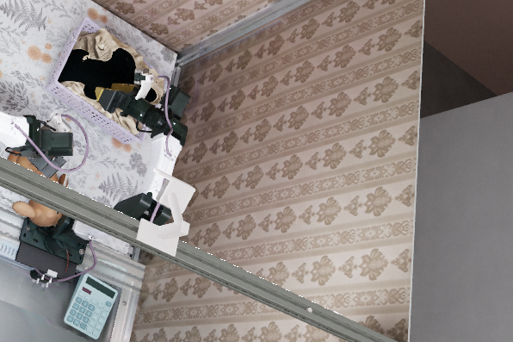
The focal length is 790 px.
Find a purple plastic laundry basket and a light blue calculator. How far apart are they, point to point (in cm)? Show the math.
Purple plastic laundry basket: pixel (51, 82), depth ~ 226.9 cm
Light blue calculator: pixel (93, 307), depth ~ 215.9 cm
Offset across the image ~ 62.8 cm
Depth offset = 226.9 - 215.9 = 11.0 cm
Distance = sqrt(offset across the image**2 + depth offset**2) = sqrt(62.8**2 + 11.0**2) = 63.8 cm
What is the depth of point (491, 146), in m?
2.474
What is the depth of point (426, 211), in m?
2.559
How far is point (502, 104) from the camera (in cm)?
251.6
